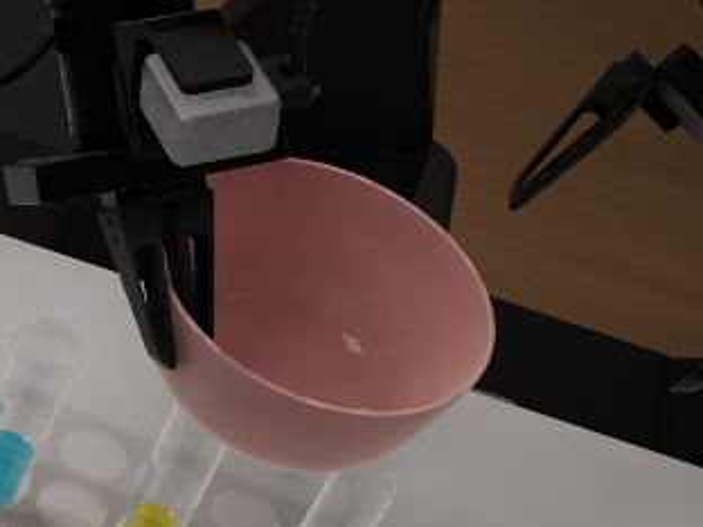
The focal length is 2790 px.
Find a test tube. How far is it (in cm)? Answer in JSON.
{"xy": [30, 399], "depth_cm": 123.3}
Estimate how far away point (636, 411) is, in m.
1.640
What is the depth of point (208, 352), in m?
1.111
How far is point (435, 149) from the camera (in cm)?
236.7
